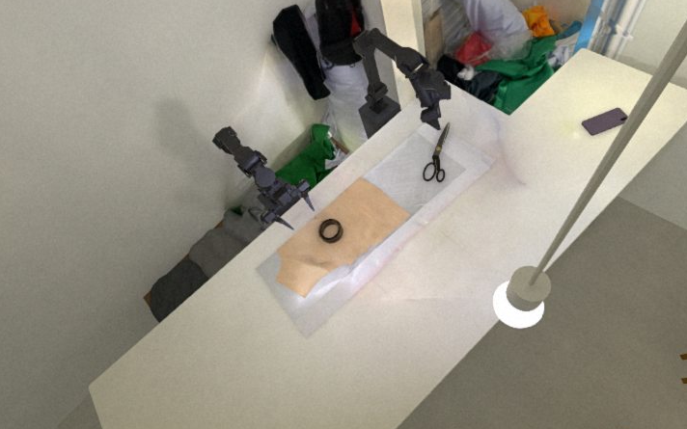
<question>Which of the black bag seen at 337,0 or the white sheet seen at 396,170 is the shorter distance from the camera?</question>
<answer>white sheet</answer>
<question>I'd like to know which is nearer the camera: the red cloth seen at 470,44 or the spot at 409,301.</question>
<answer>spot at 409,301</answer>
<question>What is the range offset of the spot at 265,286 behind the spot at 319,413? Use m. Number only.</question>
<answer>0.25</answer>
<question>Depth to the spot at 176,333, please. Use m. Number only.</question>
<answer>1.45</answer>
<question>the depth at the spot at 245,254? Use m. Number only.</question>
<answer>1.52</answer>
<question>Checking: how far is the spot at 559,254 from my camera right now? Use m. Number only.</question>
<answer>1.20</answer>
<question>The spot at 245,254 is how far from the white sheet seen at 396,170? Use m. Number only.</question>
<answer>0.71</answer>
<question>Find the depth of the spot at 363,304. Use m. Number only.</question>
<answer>1.31</answer>
